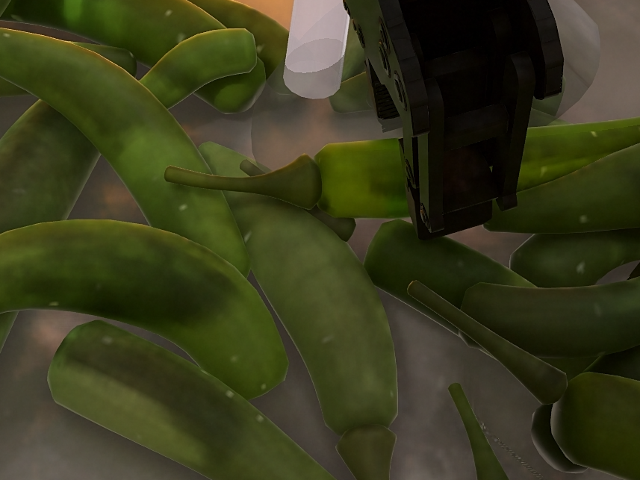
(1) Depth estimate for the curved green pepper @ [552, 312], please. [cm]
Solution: Maybe 19.6 cm.
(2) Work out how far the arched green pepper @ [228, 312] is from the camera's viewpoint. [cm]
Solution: Depth: 19.9 cm.
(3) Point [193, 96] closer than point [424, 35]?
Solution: nope
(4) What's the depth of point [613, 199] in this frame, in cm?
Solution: About 22.1 cm.
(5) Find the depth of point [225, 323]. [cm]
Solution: Looks like 19.8 cm.
